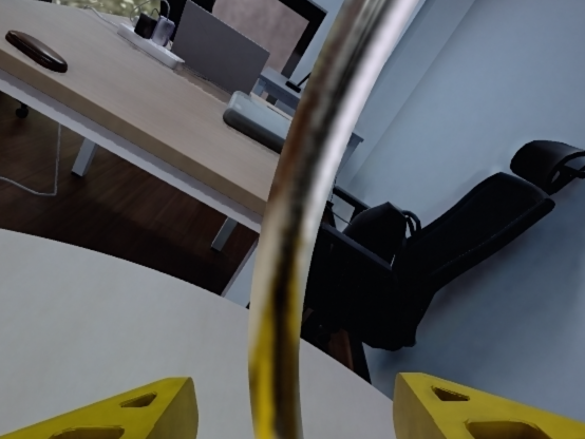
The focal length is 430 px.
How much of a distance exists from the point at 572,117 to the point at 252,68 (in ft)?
3.647

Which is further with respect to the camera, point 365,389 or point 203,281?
point 203,281

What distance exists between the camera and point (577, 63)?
1632 mm

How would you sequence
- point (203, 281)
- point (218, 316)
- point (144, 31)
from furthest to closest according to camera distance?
point (203, 281) → point (144, 31) → point (218, 316)

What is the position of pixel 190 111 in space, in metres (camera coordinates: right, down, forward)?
(-0.241, -0.255, 1.021)

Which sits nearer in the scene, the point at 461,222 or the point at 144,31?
the point at 144,31

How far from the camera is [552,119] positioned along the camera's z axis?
1586 millimetres

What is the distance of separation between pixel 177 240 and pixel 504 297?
138.8 centimetres

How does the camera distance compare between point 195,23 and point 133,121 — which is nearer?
point 133,121

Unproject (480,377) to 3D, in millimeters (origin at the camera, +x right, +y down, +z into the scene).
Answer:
(554, 465, 1249)

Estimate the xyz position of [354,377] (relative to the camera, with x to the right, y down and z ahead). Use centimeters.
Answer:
(7.0, 17.9, 47.9)

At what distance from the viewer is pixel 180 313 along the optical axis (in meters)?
0.405

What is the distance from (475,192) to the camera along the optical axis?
1.607 m

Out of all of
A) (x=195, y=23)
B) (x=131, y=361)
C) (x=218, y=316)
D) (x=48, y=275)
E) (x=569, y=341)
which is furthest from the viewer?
(x=195, y=23)

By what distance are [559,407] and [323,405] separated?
2.858 feet

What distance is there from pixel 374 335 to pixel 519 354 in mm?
398

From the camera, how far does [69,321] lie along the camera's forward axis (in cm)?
32.7

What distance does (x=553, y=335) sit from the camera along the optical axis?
1.106m

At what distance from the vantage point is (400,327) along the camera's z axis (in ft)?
4.405

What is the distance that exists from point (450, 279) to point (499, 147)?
83.3 centimetres

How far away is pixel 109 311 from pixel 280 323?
335 mm

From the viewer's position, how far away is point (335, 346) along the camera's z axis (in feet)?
6.539

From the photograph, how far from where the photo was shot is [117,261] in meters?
0.420
